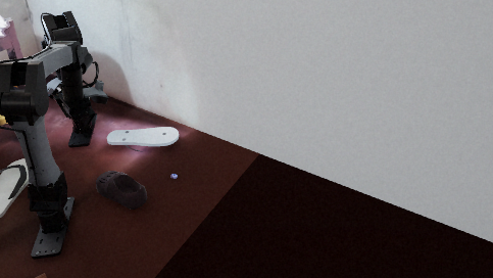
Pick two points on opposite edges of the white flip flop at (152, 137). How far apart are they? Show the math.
Physical span: about 24.0 cm
Edges: (107, 141), (178, 136)
Apparent span = sqrt((178 - 107)^2 + (141 - 136)^2) = 71 px
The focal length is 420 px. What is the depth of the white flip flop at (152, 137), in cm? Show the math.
Distance from the camera = focal length * physical span / apparent span = 420 * 24.0 / 71 = 142.0 cm
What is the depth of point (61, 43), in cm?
116.4
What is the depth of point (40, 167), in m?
1.028
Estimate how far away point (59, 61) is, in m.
1.095
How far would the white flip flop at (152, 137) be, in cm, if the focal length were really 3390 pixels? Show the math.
Distance from the camera = focal length * physical span / apparent span = 3390 * 24.0 / 71 = 1145.9 cm
